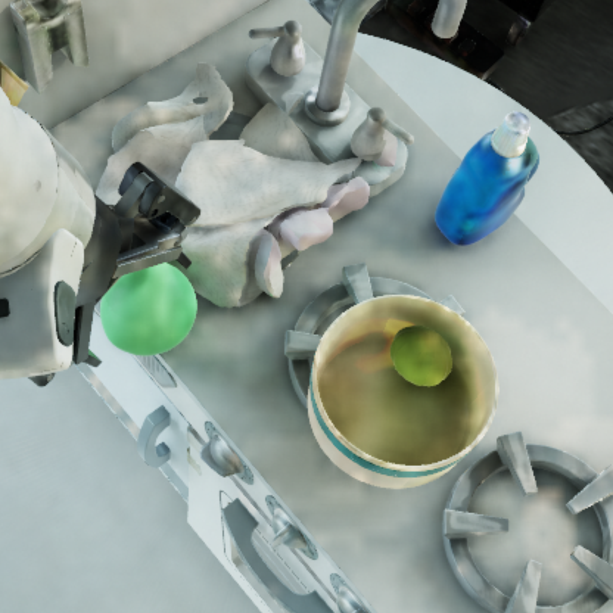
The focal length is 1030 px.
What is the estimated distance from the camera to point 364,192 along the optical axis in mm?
796

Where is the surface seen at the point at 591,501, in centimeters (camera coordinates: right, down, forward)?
(19.9, 13.6, 71.1)

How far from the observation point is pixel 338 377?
0.728 metres

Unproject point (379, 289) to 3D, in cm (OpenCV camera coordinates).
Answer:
(5.5, -1.2, 78.2)

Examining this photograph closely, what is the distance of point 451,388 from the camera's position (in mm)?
734

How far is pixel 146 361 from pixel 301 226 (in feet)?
0.565

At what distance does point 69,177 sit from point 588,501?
1.384ft

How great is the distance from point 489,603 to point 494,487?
0.288 ft

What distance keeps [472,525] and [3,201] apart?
0.392 meters

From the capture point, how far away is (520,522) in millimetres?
726

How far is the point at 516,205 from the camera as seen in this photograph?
805mm

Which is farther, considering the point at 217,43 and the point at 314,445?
the point at 217,43

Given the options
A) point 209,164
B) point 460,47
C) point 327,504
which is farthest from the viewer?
point 460,47

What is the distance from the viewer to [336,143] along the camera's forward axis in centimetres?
83.0

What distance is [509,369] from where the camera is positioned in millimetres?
778

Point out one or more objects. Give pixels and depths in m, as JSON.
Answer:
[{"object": "blue bottle", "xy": [495, 177], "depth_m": 0.741}, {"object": "green vegetable", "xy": [419, 349], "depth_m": 0.703}, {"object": "cream pot", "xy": [372, 428], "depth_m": 0.714}]

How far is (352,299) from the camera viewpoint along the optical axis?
784 mm

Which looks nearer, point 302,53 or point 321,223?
point 321,223
